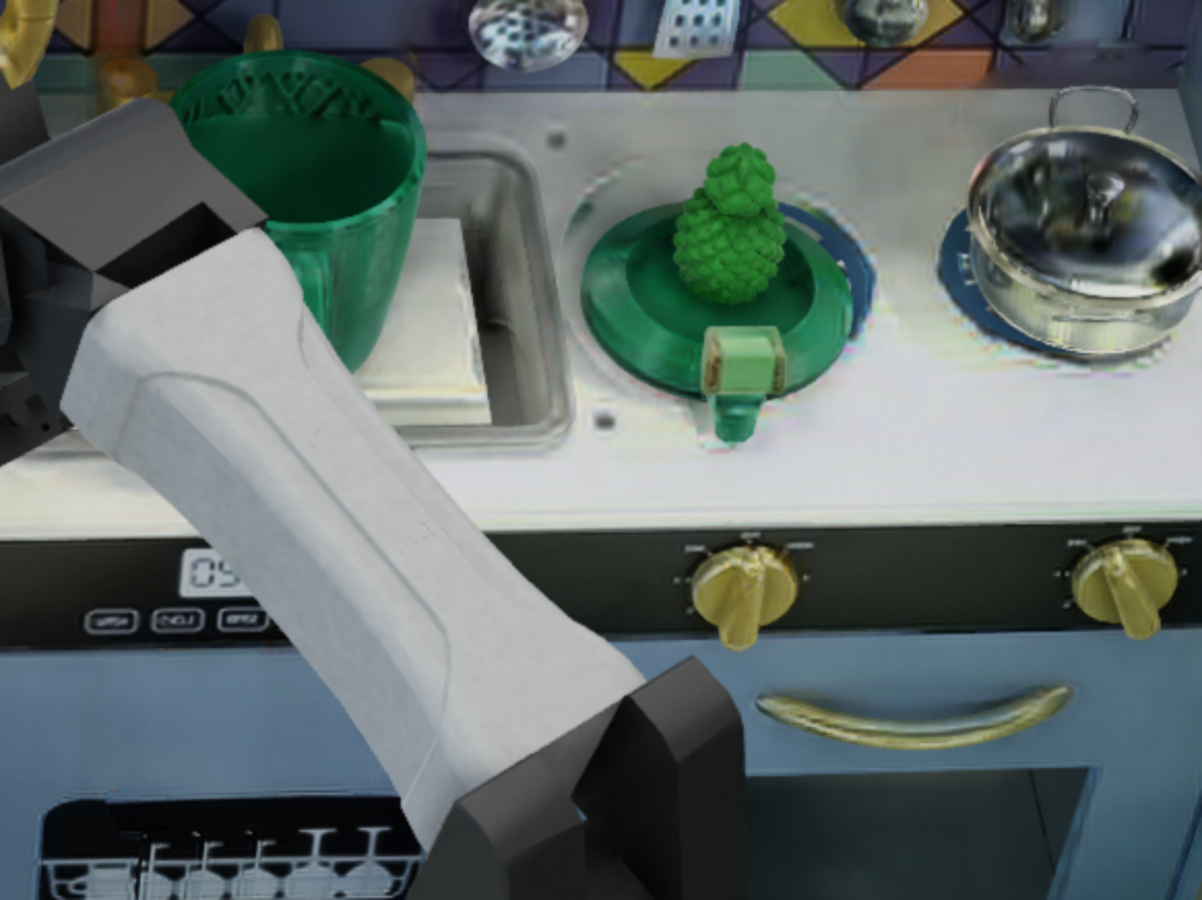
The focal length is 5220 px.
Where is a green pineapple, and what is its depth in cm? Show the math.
Position in the image: (730, 256)
Edge pixels: (685, 201), (782, 249)
Span in the image = sqrt((782 - 685)^2 + (249 - 201)^2) = 108 px
True span: about 4.1 cm
Depth = focal length * true span / span in the image = 5220 * 4.1 / 108 = 198.2 cm
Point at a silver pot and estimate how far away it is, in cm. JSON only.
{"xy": [1008, 294], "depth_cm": 198.5}
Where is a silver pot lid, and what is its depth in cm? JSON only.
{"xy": [1058, 213], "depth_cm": 198.7}
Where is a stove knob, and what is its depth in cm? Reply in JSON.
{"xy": [738, 587], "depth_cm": 193.2}
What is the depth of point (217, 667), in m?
1.954
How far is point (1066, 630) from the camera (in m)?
1.989
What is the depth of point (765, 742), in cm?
201.9
